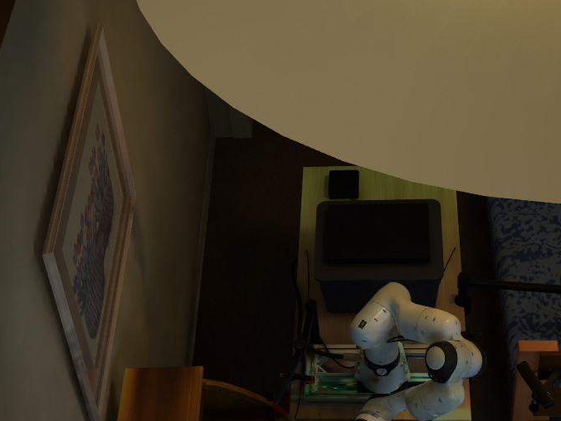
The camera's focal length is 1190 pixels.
How wide must the gripper open to fit around the small dark box?
A: 0.26 meters
B: 0.12 meters

B

distance camera the small dark box
A: 19.22 meters
B: 4.69 meters
C: 2.32 meters
D: 9.50 meters

B

